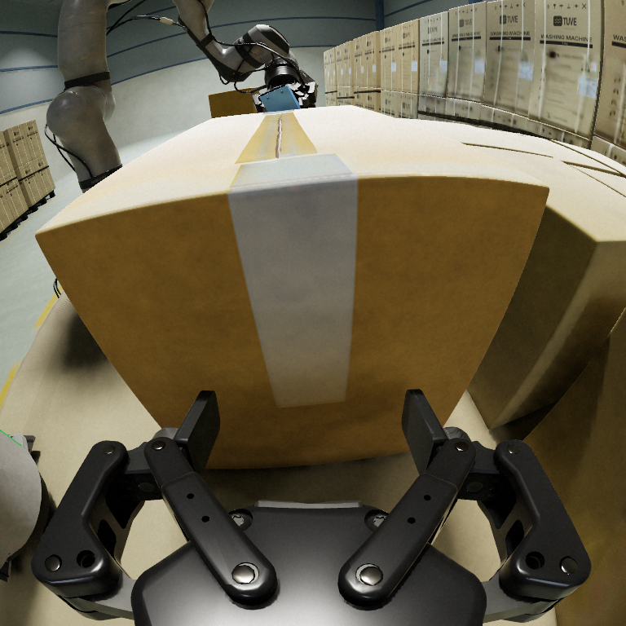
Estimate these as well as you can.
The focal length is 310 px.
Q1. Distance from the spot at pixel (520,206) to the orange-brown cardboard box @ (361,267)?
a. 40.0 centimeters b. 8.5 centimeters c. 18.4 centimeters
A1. b

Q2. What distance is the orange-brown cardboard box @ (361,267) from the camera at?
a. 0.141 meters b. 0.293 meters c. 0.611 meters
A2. a

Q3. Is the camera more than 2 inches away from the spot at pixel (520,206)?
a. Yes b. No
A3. a

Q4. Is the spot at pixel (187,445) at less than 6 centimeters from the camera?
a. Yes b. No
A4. b

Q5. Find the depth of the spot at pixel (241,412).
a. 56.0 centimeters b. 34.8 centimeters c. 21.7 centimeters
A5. c

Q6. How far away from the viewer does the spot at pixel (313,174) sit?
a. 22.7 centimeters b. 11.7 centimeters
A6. b

